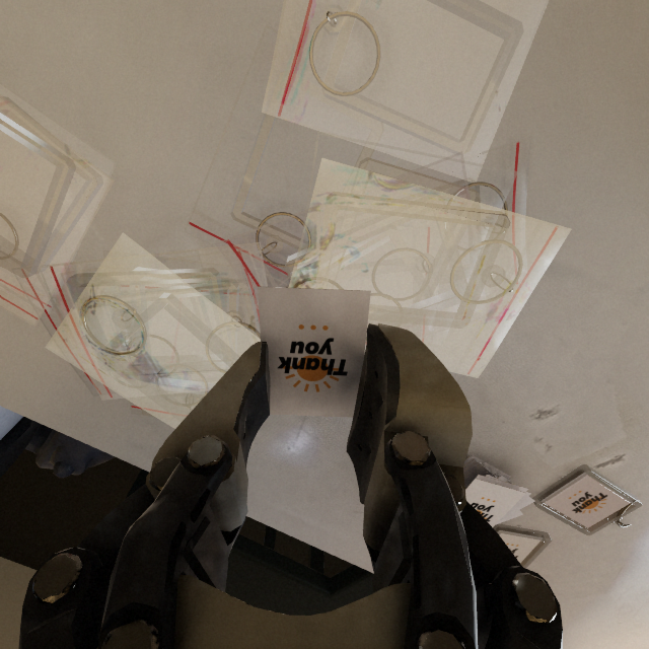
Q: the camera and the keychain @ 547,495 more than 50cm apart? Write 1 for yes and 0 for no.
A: 0
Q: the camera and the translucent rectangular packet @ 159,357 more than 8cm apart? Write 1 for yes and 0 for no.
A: 1
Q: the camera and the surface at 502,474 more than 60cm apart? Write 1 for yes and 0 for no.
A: 0
